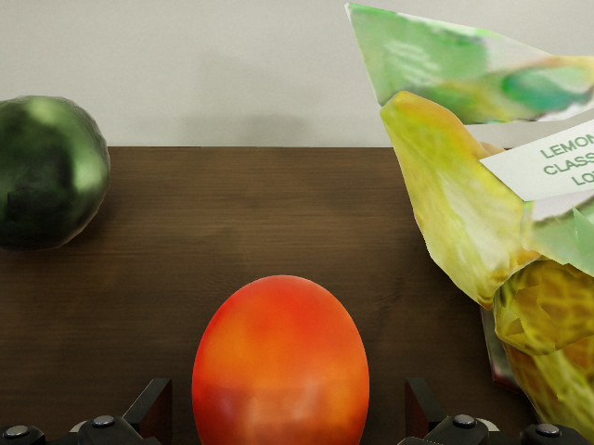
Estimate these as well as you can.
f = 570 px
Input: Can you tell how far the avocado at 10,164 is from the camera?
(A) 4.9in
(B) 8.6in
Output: B
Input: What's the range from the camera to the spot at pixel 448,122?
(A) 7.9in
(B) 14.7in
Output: A
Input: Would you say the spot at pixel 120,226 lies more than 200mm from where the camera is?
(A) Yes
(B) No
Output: A
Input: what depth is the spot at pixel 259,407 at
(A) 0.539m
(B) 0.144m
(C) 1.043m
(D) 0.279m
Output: B
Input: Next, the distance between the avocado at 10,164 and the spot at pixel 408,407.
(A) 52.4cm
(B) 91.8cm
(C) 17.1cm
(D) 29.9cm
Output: C
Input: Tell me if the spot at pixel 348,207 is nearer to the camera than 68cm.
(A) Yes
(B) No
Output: A
